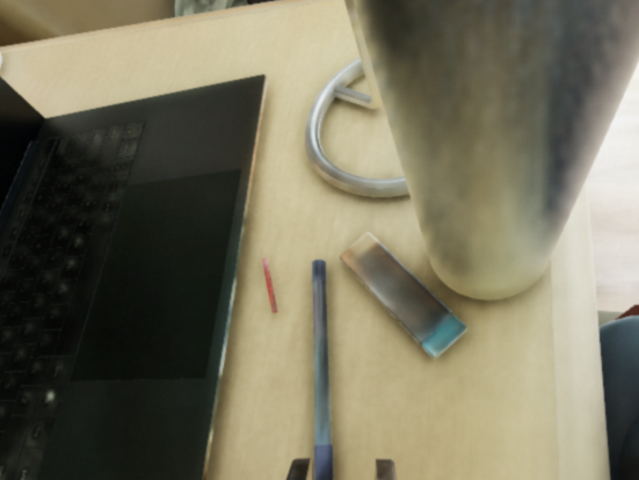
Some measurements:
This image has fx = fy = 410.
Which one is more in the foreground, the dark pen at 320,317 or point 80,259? Between the dark pen at 320,317 and point 80,259, the lens is nearest to the dark pen at 320,317.
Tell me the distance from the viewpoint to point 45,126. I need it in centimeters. The camera sees point 45,126 at a depth of 42.7 cm.
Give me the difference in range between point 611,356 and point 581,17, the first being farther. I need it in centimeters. Point 611,356 is farther from the camera than point 581,17 by 16.8 cm.
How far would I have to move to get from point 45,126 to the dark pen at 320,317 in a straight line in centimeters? Between point 45,126 and the dark pen at 320,317, the distance is 34.6 cm.
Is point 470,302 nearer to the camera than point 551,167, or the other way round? Weighing point 551,167 against point 470,302 for camera distance, the nearer is point 551,167.
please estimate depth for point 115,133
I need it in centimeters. Measured from the camera, point 115,133 is 38.7 cm away.
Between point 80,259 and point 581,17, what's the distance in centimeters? The direct distance between point 80,259 and point 581,17 works out to 34.1 cm.
